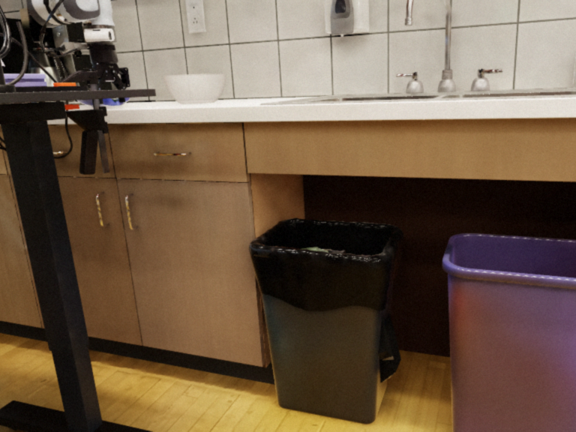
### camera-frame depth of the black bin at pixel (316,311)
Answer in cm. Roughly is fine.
124cm

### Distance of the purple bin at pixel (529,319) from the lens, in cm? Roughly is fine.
102cm

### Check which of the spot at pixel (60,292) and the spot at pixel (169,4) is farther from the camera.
The spot at pixel (169,4)

